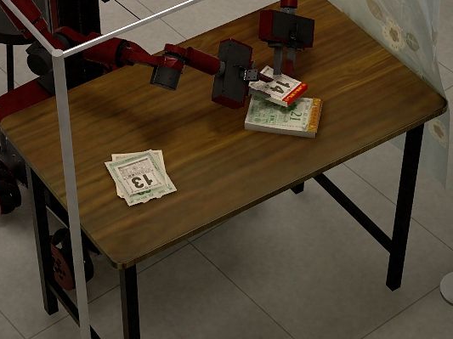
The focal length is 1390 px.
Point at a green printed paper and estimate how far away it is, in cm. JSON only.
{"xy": [114, 163], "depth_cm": 343.8}
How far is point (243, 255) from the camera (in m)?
4.213
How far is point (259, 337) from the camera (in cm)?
398.8
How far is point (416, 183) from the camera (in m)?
4.418
